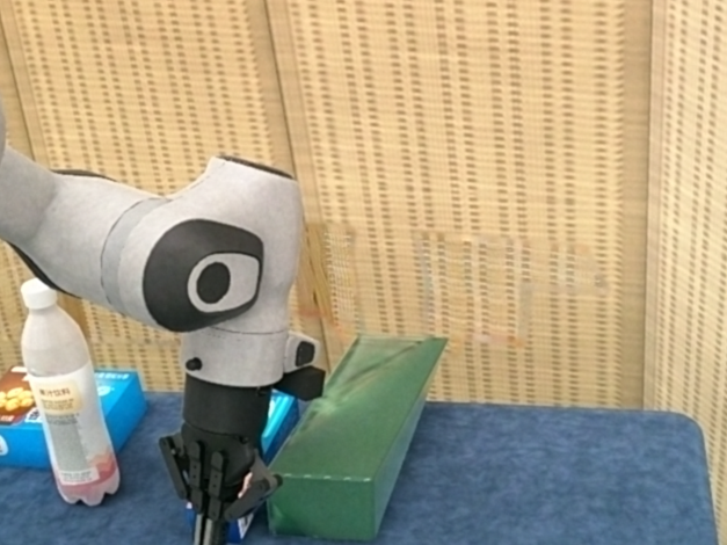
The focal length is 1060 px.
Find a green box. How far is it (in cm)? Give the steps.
Location: (370, 394)
Edges: (302, 415), (405, 453)
Apparent size = sqrt((405 - 302)^2 + (453 - 415)^2) = 110 px
Actual size: about 11.6 cm
Depth = focal length * actual size / apparent size = 1060 * 11.6 / 110 = 111.8 cm
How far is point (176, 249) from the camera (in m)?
0.758
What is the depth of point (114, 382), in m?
1.247
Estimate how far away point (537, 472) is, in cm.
116.1
